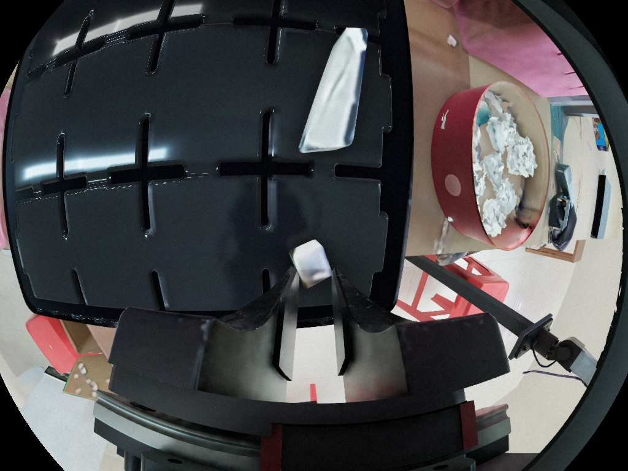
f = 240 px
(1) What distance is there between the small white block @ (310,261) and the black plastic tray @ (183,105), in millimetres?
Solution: Around 126 millimetres.
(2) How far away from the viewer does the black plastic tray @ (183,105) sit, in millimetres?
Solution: Around 115 millimetres.
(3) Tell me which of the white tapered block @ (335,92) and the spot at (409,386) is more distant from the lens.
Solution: The white tapered block @ (335,92).
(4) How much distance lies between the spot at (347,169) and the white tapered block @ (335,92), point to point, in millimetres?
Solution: Around 54 millimetres.
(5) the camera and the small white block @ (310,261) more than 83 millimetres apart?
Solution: Yes.
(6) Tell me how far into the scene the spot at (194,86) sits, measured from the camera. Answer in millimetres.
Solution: Around 114 millimetres.
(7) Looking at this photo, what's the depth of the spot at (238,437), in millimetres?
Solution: Around 26 millimetres.
